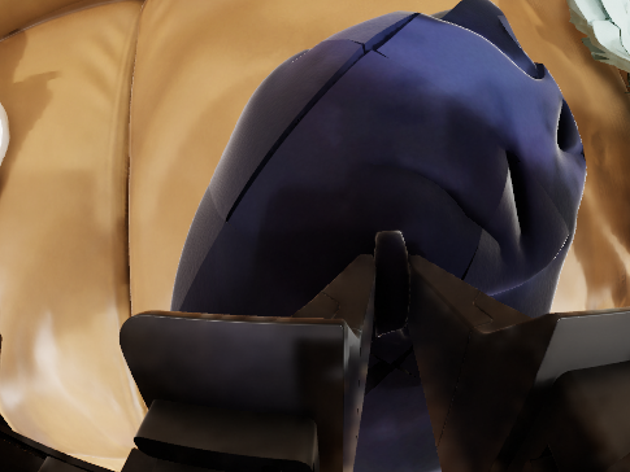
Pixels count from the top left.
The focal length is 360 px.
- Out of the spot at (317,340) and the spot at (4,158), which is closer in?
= spot at (317,340)
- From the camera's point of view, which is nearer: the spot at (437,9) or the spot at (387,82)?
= spot at (387,82)
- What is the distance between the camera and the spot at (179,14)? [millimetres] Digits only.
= 307
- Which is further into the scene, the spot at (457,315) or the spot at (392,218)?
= spot at (392,218)
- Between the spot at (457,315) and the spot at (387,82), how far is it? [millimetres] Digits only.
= 118
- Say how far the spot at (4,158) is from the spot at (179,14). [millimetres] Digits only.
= 231
